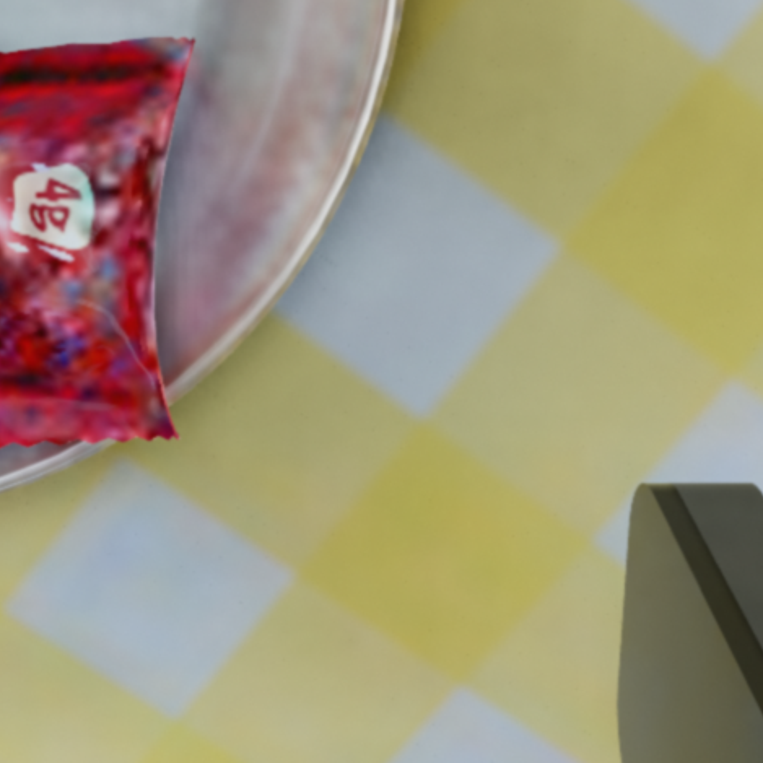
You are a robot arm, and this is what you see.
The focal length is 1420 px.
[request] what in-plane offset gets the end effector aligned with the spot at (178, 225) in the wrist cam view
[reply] Left 0.7 cm, then up 0.3 cm.
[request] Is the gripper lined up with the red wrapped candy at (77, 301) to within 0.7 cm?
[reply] No.
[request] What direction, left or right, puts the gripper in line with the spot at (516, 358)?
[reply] Right.
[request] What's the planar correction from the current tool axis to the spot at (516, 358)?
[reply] Right 3.3 cm, then down 1.5 cm.
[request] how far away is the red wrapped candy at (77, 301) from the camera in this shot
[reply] About 15.2 cm.
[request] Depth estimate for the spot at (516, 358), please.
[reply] About 17.3 cm.
